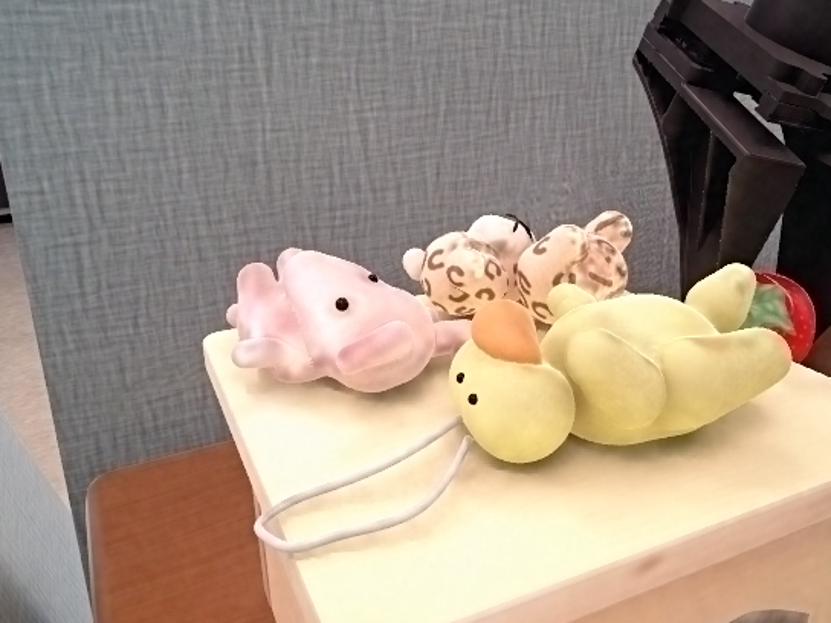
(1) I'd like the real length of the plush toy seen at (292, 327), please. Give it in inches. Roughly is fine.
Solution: ~2 in
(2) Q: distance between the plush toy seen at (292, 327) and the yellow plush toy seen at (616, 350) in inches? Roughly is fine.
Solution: ~3 in
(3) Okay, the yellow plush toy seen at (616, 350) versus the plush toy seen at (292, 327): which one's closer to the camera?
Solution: the yellow plush toy
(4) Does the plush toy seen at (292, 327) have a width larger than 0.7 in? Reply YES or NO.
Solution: YES
